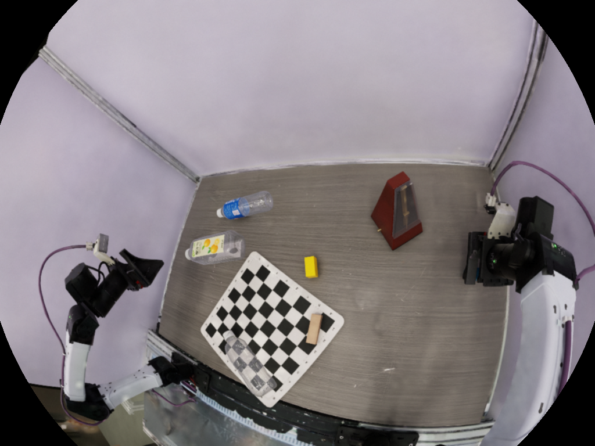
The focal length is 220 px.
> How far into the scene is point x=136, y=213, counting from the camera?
68.7 cm, roughly.
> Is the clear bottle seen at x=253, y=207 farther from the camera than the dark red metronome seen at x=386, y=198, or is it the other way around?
The more distant is the clear bottle.
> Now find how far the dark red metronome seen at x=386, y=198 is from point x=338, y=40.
approx 33.0 cm
